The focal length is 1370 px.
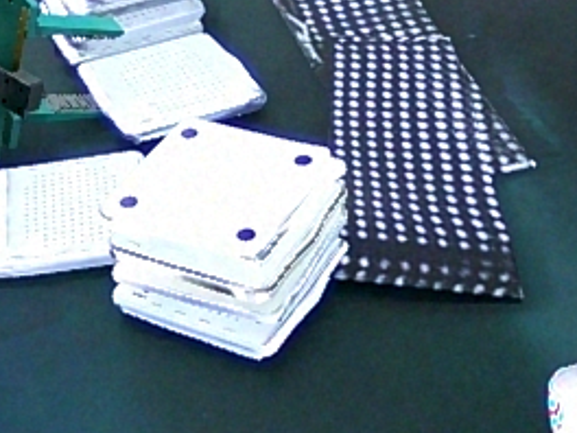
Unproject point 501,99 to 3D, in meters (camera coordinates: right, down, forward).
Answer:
(0.161, -0.089, 1.077)

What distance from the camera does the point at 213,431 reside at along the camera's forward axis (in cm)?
82.0

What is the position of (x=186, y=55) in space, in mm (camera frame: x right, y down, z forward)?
(-82, -131, 1115)

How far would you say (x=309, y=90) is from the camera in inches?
43.40

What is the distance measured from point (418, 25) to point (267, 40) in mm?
125

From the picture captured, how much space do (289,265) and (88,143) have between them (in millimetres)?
288

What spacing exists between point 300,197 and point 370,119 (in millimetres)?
222

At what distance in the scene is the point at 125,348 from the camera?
2.884ft

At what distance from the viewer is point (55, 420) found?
83.2cm

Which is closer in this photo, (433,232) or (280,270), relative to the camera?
(280,270)

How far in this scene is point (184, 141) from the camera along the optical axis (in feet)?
2.971

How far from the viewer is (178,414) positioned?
0.832 m

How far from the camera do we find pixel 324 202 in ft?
2.893

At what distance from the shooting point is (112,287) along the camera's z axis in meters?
0.927

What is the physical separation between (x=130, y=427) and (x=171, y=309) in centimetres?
8.6
